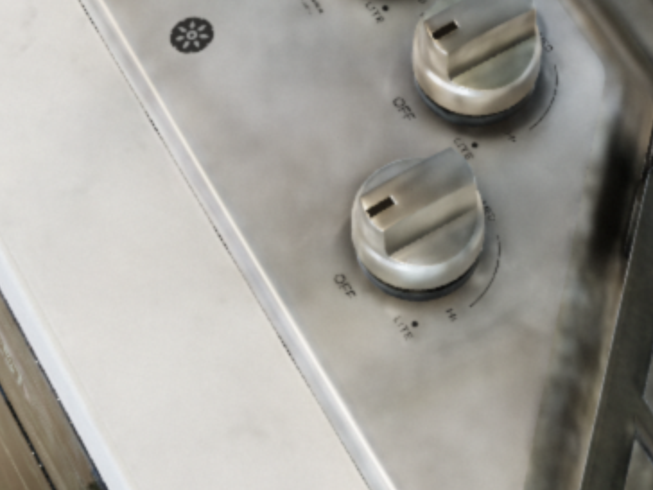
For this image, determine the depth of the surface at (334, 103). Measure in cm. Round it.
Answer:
80 cm
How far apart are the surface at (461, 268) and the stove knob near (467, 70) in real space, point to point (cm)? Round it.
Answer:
7 cm
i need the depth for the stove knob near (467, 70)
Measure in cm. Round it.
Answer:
77 cm
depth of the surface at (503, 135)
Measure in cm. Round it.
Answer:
79 cm
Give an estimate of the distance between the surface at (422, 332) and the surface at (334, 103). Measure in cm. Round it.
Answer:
9 cm
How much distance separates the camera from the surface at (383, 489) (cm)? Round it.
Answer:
73 cm
